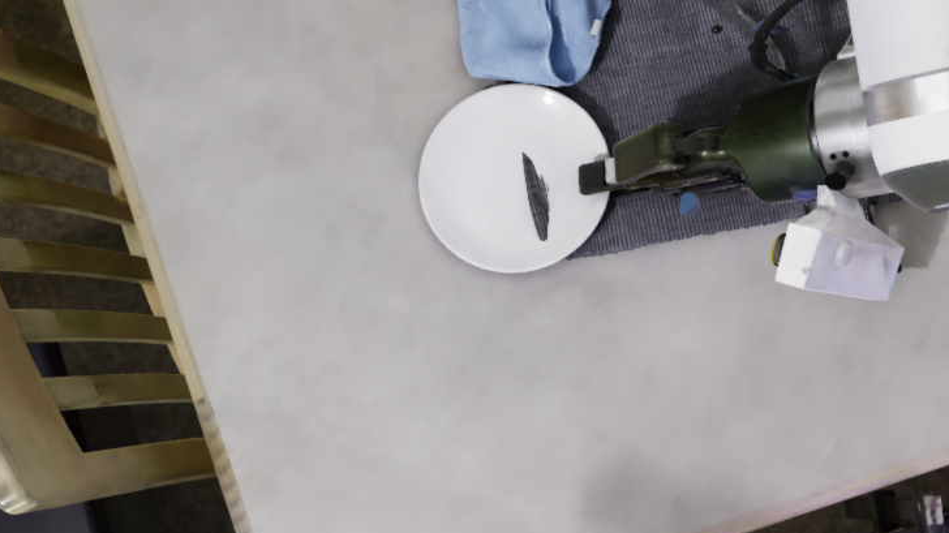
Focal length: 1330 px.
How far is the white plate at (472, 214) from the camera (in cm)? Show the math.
Physical span ≈ 13.9 cm
Opposite edges: (514, 83), (514, 272)
Apparent span = 272 − 83 = 189 px
Depth = focal length × physical span ÷ apparent span = 1330 × 13.9 ÷ 189 = 97.8 cm
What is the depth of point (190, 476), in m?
1.09
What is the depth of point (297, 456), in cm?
98.6
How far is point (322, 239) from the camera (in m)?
1.00
